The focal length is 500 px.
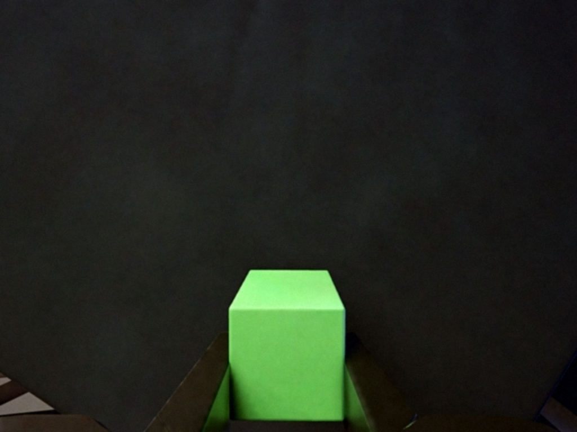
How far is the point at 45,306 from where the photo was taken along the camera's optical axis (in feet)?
0.729

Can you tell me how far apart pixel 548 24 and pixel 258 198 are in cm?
14.2

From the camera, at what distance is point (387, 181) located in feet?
0.704

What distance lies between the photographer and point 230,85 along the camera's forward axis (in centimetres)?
21.7

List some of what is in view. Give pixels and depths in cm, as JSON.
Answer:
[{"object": "green block", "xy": [293, 313], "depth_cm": 12.3}]

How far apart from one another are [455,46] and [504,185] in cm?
6.2

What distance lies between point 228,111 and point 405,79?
77 millimetres

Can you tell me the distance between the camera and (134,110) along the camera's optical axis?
22.0 cm

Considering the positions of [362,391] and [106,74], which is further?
[106,74]

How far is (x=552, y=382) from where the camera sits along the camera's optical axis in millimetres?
212

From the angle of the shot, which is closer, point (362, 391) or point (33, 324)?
point (362, 391)

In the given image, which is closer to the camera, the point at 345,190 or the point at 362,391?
the point at 362,391

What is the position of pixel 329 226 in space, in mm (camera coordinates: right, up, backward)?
(18, -5, -216)

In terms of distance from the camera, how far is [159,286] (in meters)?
0.220

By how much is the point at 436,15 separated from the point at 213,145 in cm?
11.0

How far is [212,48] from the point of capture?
0.218 m

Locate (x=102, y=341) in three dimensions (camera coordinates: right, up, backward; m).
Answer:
(-0.082, -0.055, -0.221)

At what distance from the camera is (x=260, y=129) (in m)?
0.217
